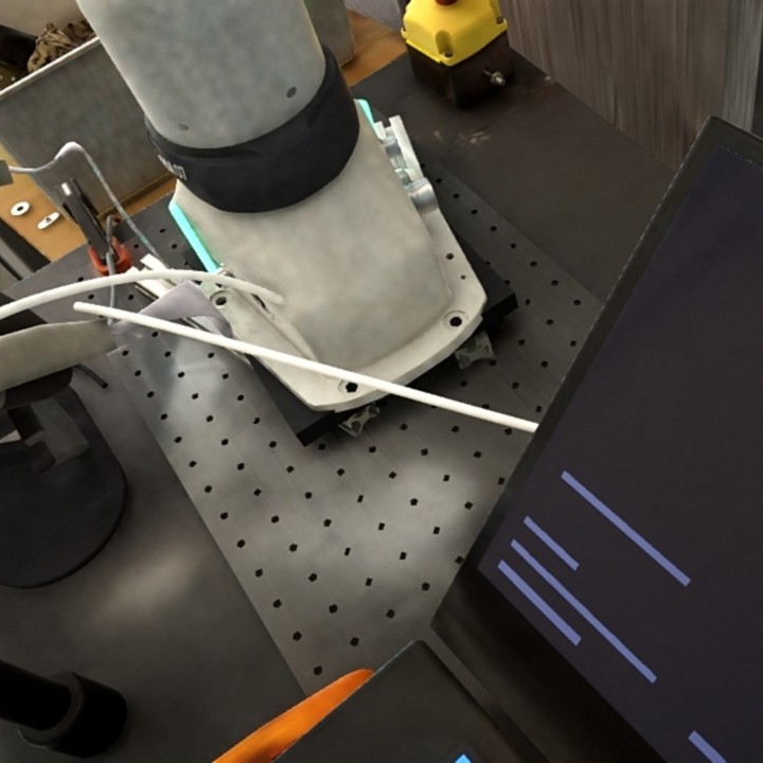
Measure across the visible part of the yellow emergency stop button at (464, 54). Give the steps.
Actual span ≈ 9.4 cm
Opposite edges: (407, 54), (510, 54)
Span in pixels = 510 − 407 = 103 px
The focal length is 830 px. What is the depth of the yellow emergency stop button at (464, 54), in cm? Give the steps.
Depth = focal length × actual span ÷ span in pixels = 830 × 9.4 ÷ 103 = 75.7 cm
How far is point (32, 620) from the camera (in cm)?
53.3
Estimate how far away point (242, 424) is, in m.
0.578
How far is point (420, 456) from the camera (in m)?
0.542
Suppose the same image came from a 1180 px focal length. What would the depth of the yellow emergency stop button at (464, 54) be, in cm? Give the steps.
Depth = focal length × actual span ÷ span in pixels = 1180 × 9.4 ÷ 103 = 107.7 cm
